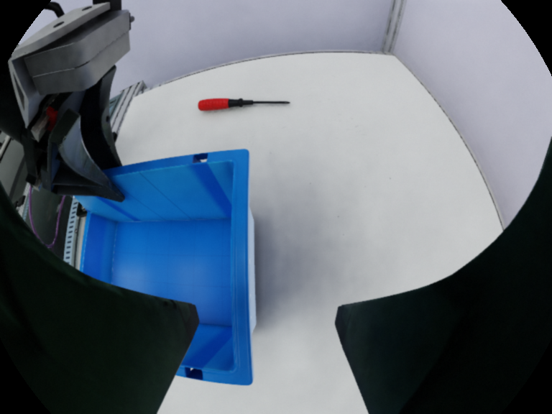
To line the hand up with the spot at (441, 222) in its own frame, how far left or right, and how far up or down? 9.5 inches to the right / 0.7 inches down.
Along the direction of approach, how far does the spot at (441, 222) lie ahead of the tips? 6.0 inches.
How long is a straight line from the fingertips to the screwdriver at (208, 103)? 13.7 inches.
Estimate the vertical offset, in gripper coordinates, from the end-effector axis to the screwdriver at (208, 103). 6.3 inches up.
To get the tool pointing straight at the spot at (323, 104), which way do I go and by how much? 3.4 inches to the right / 6.1 inches up.
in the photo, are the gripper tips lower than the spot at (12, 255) Yes.
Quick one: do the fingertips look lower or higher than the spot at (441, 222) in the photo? Lower.
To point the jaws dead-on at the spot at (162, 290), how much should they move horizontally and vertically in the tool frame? 5.0 inches to the left / 3.3 inches down.
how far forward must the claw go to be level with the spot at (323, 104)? 11.4 inches.
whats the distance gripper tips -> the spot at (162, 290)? 7.3 inches.
